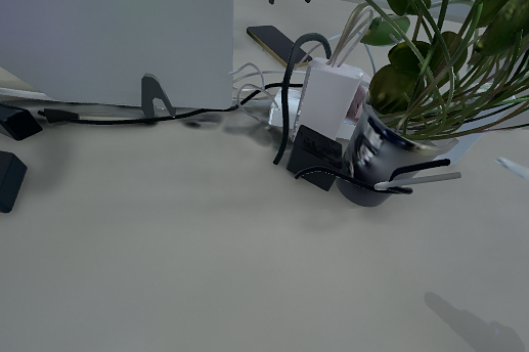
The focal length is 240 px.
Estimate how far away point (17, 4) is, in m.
0.224
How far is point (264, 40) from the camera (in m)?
0.522
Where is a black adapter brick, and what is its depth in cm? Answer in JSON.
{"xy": [325, 156], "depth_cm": 30.1}
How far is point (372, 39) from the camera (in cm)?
27.5
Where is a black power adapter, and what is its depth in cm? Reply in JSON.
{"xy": [4, 118], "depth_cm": 26.3}
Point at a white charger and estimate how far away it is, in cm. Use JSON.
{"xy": [342, 79], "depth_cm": 29.0}
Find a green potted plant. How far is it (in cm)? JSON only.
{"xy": [381, 128], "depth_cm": 23.2}
